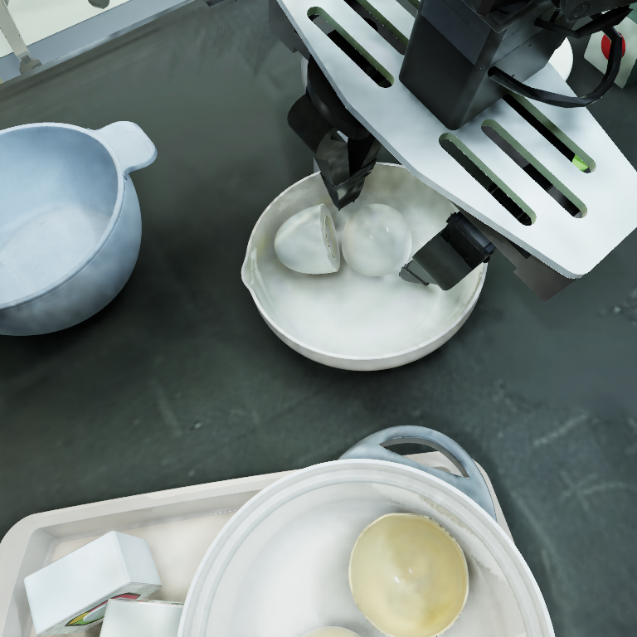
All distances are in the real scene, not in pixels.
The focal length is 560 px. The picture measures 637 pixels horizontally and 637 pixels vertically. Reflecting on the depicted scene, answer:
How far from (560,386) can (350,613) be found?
13.9cm

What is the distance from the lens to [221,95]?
0.381 meters

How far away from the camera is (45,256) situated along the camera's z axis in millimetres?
328

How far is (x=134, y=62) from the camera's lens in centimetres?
40.7

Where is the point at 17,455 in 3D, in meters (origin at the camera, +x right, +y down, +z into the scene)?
(-0.150, 0.068, 0.276)

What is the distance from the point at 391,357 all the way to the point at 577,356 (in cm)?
9.7

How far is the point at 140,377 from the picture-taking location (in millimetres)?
289

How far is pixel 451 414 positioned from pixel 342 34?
0.554 feet

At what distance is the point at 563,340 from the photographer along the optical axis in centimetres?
27.4

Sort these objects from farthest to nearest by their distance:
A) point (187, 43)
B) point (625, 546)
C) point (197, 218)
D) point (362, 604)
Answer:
point (187, 43), point (197, 218), point (625, 546), point (362, 604)

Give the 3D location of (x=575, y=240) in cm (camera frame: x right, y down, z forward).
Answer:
(7.9, -2.4, 17.2)

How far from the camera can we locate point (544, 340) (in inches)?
10.81

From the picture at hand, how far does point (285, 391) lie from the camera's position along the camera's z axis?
0.908 ft

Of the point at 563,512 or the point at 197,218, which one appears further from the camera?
the point at 197,218

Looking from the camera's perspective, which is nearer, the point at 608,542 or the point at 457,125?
the point at 457,125

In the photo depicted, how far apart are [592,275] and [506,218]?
0.468 ft

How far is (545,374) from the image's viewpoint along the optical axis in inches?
10.50
